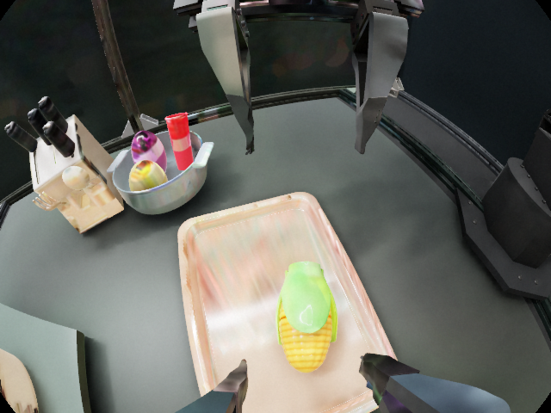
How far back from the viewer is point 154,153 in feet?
0.80

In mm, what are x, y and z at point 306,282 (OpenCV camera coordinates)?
(21, 51, 148)

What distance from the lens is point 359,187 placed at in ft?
0.88

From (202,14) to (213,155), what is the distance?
0.24m

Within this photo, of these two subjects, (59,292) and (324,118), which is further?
(324,118)

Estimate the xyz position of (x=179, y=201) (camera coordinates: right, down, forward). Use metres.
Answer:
(-0.103, -0.005, 0.232)

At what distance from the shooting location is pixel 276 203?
0.24m

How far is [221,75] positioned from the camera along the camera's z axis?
0.10m

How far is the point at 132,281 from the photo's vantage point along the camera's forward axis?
0.19 metres

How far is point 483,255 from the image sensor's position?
17.4 centimetres

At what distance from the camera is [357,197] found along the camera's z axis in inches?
10.11

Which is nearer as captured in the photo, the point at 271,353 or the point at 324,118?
the point at 271,353

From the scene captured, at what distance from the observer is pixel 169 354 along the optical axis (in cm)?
14.9

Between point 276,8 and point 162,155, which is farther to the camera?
point 162,155

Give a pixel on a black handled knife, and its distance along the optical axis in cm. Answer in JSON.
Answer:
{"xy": [27, 140], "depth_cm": 12.6}

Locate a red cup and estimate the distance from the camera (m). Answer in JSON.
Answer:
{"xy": [181, 148], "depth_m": 0.256}

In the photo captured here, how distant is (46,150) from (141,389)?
0.826 feet

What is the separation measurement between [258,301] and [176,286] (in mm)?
80

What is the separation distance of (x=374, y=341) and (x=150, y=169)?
262 millimetres
